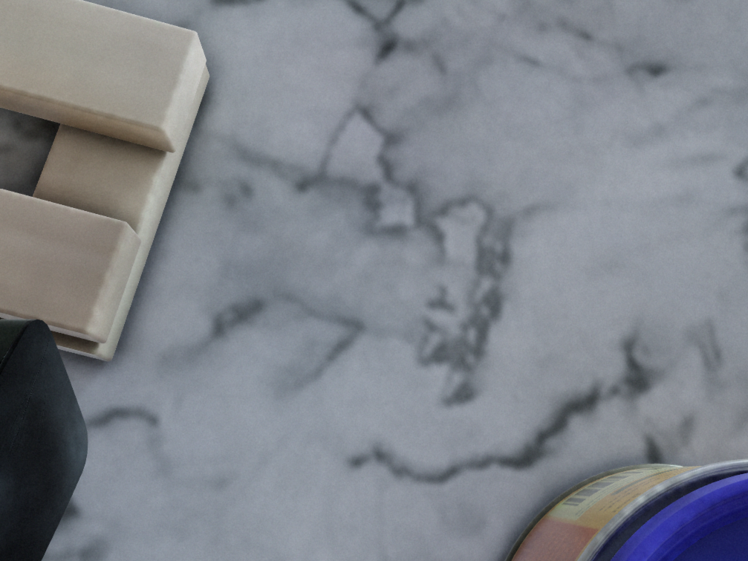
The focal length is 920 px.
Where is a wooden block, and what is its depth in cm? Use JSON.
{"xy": [42, 33], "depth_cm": 20.0}
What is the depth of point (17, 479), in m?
0.092
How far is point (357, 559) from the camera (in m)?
0.213
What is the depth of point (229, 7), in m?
0.239
